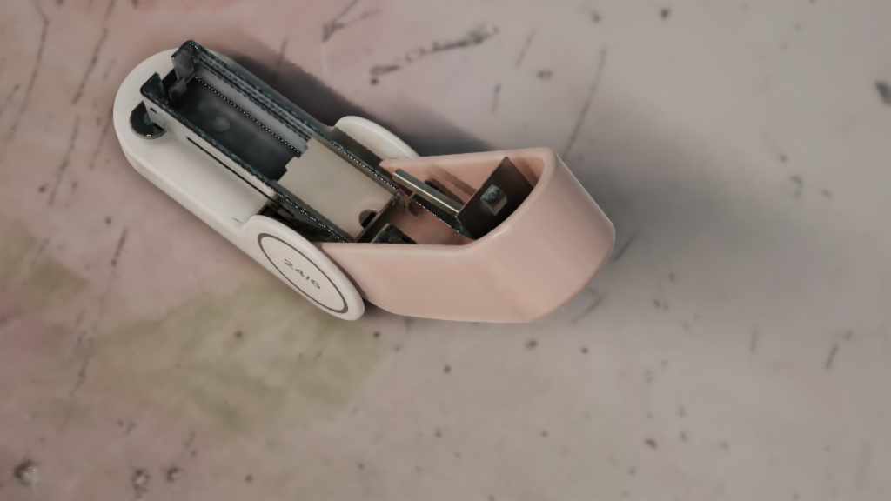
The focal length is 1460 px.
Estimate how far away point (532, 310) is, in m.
0.21
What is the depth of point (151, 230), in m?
0.27
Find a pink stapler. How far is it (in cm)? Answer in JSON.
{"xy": [305, 188], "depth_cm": 25.6}
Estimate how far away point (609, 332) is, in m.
0.27
